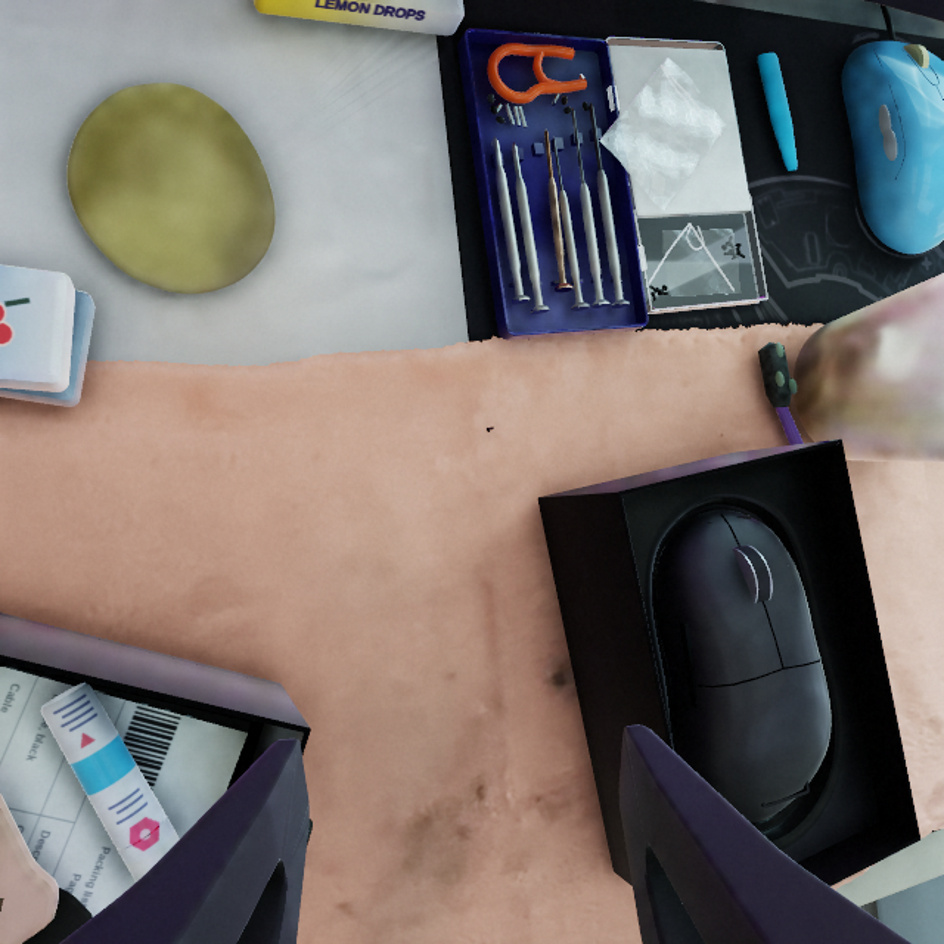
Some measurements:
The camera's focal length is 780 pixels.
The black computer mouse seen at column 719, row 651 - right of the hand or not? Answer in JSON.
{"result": true}
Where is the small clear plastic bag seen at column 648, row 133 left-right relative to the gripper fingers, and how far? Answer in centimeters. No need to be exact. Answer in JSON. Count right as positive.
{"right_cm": 9}
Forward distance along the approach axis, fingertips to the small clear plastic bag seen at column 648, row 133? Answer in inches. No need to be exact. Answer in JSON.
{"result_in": 12}
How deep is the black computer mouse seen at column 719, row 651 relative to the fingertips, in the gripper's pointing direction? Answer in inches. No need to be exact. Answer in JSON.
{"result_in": 6}
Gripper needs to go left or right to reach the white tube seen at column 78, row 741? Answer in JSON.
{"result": "left"}
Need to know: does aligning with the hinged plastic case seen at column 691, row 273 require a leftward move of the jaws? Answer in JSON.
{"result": false}
